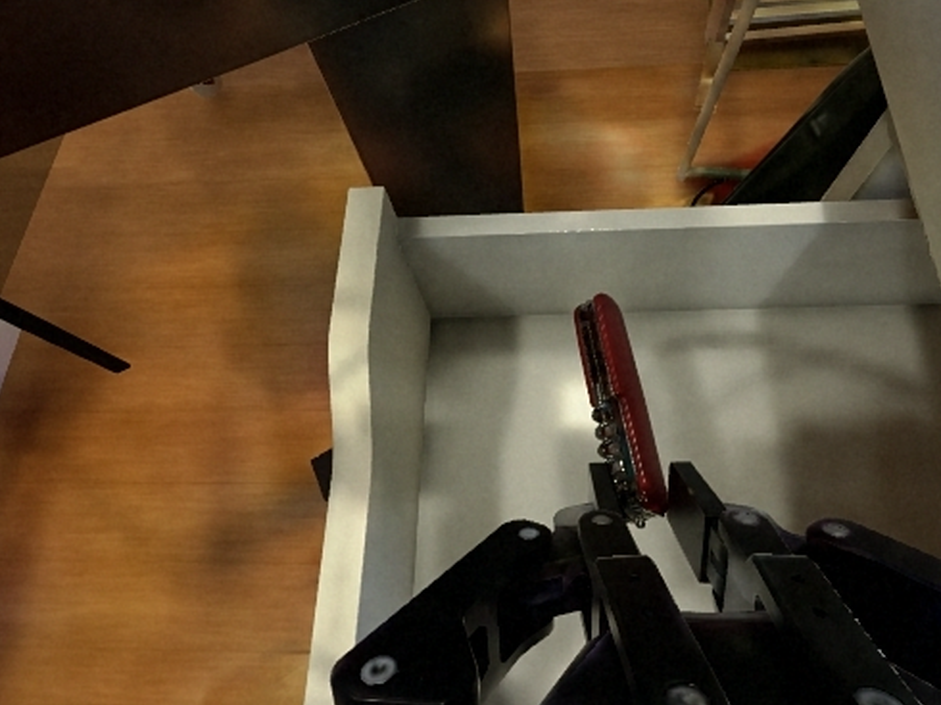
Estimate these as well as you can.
If you want to line up with pixel (x=602, y=350), is it a left or a right move? left
If you want to line up with pixel (x=354, y=50), is it a left or a right move? left
If you want to line up with pixel (x=461, y=437), is it a left or a right move? left
What is the remaining forward travel for the fingers to reach pixel (x=461, y=437)? 3.8 in
How far in front of the end effector tip, along its axis, is pixel (x=602, y=350)? 1.1 in
vertical gripper-frame offset to pixel (x=602, y=350)? up: 1.7 in
